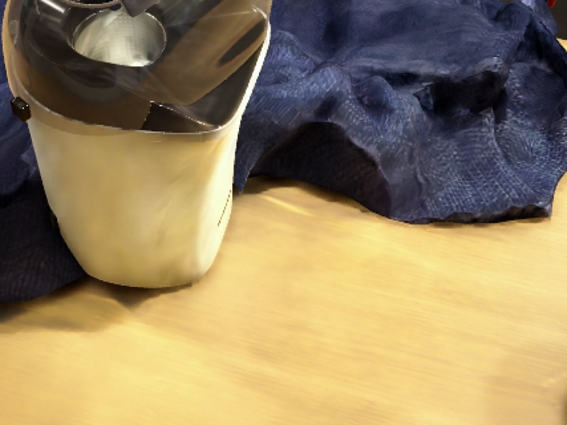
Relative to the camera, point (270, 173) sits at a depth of 41.6 inches.
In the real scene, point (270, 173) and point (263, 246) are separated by 2.6 inches, point to point.
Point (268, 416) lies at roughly 36.6 inches from the camera.
